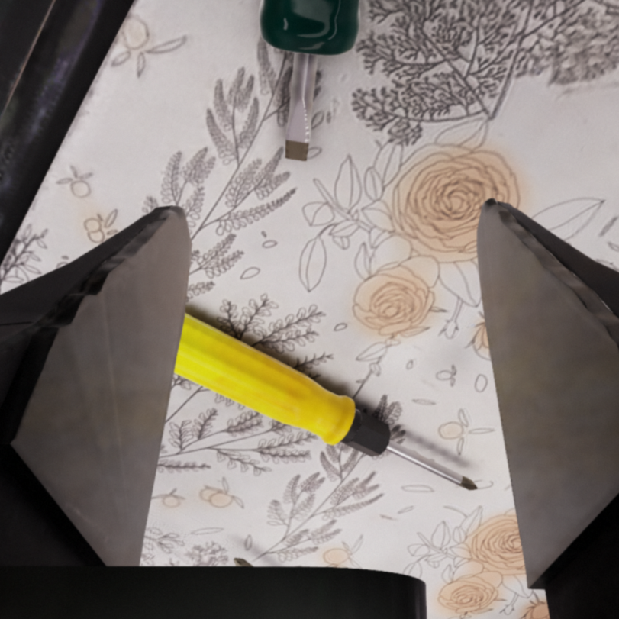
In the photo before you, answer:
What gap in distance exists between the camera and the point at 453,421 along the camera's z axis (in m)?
0.291

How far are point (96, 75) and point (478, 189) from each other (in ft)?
0.377

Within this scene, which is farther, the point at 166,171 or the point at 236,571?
the point at 166,171

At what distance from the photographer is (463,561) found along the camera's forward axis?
0.343m

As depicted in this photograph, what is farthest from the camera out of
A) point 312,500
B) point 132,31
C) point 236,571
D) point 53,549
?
point 312,500

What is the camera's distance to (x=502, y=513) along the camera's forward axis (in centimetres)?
32.2

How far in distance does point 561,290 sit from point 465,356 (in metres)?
0.175

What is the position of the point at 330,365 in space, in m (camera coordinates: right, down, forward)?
(0.008, 0.020, 0.276)

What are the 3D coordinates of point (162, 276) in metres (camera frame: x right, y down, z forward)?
(-0.025, -0.006, 0.133)

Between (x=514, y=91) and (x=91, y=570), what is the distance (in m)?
0.206

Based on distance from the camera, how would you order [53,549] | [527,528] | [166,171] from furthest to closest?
[166,171] > [527,528] > [53,549]

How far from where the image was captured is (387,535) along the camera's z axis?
33.3 centimetres

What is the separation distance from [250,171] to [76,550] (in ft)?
0.479

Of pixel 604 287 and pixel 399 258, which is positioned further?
pixel 399 258

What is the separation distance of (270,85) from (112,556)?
0.141 metres

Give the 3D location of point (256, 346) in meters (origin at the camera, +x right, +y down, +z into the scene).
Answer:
(-0.019, 0.013, 0.272)

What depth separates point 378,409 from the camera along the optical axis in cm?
28.8

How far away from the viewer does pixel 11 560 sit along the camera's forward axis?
8.4 centimetres

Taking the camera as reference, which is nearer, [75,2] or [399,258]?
[75,2]

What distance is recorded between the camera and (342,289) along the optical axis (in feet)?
0.838

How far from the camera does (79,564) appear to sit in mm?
105

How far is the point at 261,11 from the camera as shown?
18.2cm

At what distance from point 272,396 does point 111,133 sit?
0.099m
